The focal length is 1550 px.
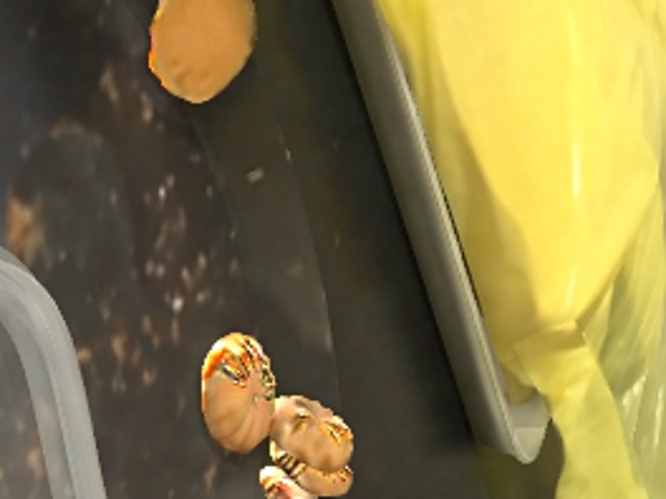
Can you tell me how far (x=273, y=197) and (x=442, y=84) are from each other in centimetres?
12.1

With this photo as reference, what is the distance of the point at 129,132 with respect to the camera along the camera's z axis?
1.515 ft

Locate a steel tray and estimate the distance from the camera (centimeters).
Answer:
(427,217), 65.1 centimeters

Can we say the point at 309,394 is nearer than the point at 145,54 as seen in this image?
No

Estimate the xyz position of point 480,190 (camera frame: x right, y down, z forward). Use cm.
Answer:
(6.2, -2.5, 64.6)

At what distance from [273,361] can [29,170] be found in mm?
147

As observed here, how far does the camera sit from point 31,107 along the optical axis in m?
0.417

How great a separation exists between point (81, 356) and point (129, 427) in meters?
0.031

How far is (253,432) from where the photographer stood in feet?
1.633

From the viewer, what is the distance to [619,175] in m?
0.777

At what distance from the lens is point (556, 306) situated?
710 millimetres

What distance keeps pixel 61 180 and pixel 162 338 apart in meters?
0.066

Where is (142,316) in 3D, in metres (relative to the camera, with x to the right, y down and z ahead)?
(-0.056, 0.020, 0.460)

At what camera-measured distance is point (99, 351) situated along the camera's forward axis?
0.438 meters

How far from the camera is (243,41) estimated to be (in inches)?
19.43

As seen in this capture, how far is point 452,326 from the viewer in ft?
2.243
